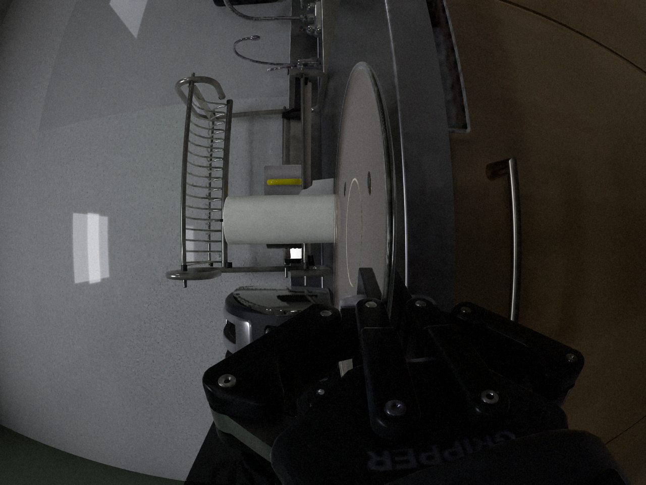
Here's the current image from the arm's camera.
<question>Tell me the distance from the viewpoint to the glass turntable at (356, 235).</question>
<answer>237 millimetres.</answer>
<question>How much distance separates the camera from the spot at pixel (54, 463)?</question>
<answer>768 millimetres.</answer>
<question>Would you say the white paper towel roll at (299, 219) is behind the tap spout at (229, 7), depth-wise, from the camera's view? Yes or no?</question>
<answer>No.</answer>
<question>Estimate how far from the lens the dish drainer at (292, 125) is.</question>
<answer>843 millimetres.</answer>
<question>how far between the spot at pixel (54, 463) and the white paper towel roll at (299, 219)</question>
<answer>1523 millimetres.</answer>
